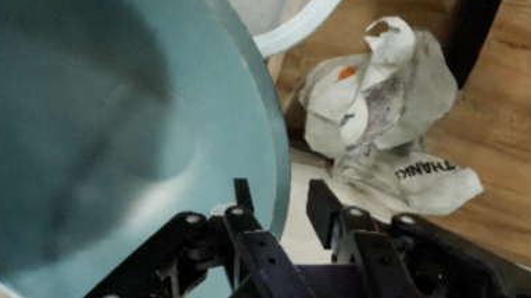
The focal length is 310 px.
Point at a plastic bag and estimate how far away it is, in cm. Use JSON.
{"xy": [343, 106], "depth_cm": 63.9}
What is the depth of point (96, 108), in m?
0.32
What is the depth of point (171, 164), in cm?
32.5
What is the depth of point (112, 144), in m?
0.33
